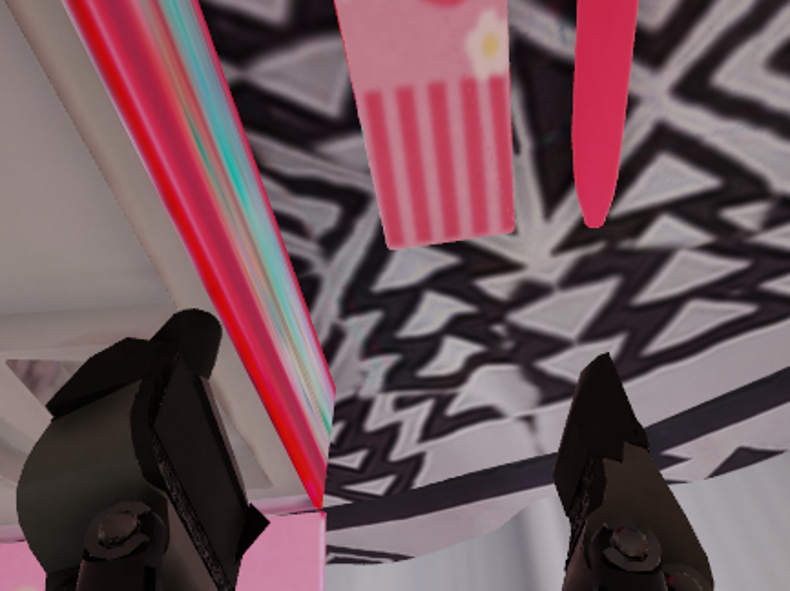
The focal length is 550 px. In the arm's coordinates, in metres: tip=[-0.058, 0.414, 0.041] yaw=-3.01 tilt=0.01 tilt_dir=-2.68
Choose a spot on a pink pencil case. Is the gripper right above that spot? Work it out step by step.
Pink pencil case: pixel (442, 157)
Where the gripper would land: (402, 240)
Error right in the picture ≈ 0.013 m
Error up in the picture ≈ 0.028 m
Picture right, in the arm's axes = (cos(yaw), sin(yaw)) = (cos(-3.01), sin(-3.01)) = (-0.991, -0.131)
Picture up, in the arm's axes = (-sin(yaw), cos(yaw)) = (0.131, -0.991)
Move = error right × picture right + error up × picture up = 0.013 × (-0.991, -0.131) + 0.028 × (0.131, -0.991) = (-0.009, -0.029) m
New position = tip + move = (-0.058, 0.414) + (-0.009, -0.029) = (-0.067, 0.385) m
Length of the move = √((-0.009)² + (-0.029)²) = 0.030 m
Lined up (within 0.02 m)? 0.030 ≥ 0.02, so no
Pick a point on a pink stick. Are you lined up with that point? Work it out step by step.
Pink stick: pixel (592, 148)
Where the gripper would land: (402, 240)
Error right in the picture ≈ 0.056 m
Error up in the picture ≈ 0.028 m
Picture right, in the arm's axes = (cos(yaw), sin(yaw)) = (cos(-3.01), sin(-3.01)) = (-0.991, -0.131)
Picture up, in the arm's axes = (-sin(yaw), cos(yaw)) = (0.131, -0.991)
Move = error right × picture right + error up × picture up = 0.056 × (-0.991, -0.131) + 0.028 × (0.131, -0.991) = (-0.052, -0.035) m
New position = tip + move = (-0.058, 0.414) + (-0.052, -0.035) = (-0.110, 0.379) m
Length of the move = √((-0.052)² + (-0.035)²) = 0.063 m
Lined up (within 0.02 m)? 0.063 ≥ 0.02, so no
